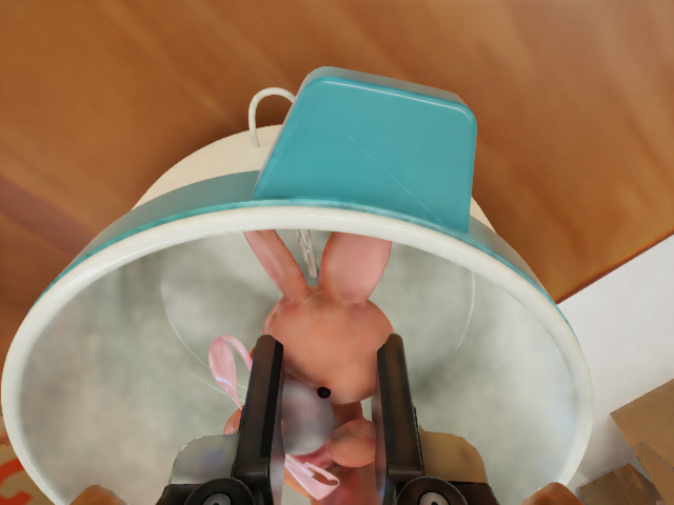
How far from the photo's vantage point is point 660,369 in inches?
49.10

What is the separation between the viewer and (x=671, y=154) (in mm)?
130

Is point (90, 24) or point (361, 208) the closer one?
point (361, 208)

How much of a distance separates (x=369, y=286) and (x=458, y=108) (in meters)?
0.052

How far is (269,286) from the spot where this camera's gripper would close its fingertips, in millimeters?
38

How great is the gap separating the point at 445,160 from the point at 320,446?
0.242 feet

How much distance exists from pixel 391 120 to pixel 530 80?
70mm

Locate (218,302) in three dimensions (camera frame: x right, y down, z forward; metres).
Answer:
(-0.038, 0.016, 0.152)

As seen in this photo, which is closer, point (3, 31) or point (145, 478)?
point (3, 31)

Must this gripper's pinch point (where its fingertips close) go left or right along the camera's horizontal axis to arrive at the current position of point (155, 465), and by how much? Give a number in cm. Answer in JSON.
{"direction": "left", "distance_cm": 5.3}

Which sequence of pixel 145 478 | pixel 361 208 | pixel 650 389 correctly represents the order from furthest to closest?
pixel 650 389 > pixel 145 478 > pixel 361 208

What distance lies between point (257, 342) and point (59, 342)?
43 millimetres

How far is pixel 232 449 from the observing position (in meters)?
0.090

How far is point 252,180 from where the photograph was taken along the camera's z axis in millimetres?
81

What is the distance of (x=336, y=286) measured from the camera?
11.0 cm

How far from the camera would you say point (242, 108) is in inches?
4.80

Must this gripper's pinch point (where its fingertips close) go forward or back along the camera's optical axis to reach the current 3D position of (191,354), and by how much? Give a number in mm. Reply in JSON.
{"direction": "forward", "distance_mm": 44}

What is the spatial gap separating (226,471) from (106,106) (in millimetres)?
94

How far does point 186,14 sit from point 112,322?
0.283ft

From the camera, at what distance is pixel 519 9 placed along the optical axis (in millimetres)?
110

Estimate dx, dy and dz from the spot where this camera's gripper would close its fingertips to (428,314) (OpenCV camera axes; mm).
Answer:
(32, -7, 35)

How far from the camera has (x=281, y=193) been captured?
7.4 cm

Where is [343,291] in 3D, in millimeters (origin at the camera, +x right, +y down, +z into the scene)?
(2, 9, 111)

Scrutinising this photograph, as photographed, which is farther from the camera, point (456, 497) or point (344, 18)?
point (344, 18)

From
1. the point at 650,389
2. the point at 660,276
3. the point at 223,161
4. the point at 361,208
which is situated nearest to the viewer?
the point at 361,208

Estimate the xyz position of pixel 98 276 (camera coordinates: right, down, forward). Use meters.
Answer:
(-0.039, 0.004, 0.077)

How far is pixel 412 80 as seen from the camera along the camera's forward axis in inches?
4.67
